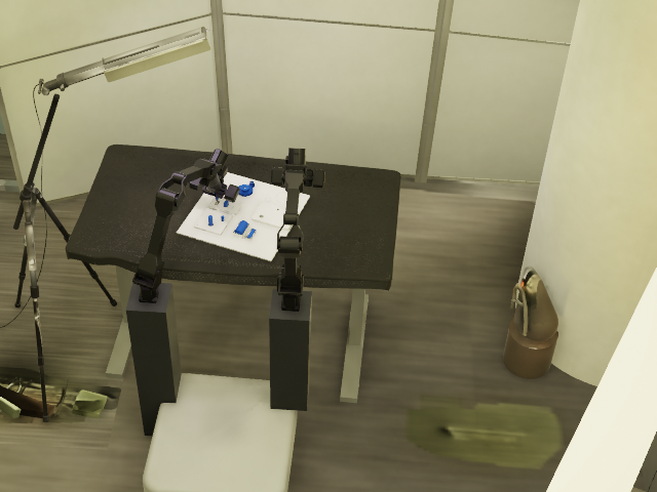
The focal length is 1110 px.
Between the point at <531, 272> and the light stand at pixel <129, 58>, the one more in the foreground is the light stand at pixel <129, 58>.
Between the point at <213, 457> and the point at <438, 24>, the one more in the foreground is the point at <213, 457>.
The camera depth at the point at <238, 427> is 4.2 meters.
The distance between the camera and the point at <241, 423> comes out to 4.2 meters.
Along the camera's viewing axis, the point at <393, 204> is 4.3 meters out.
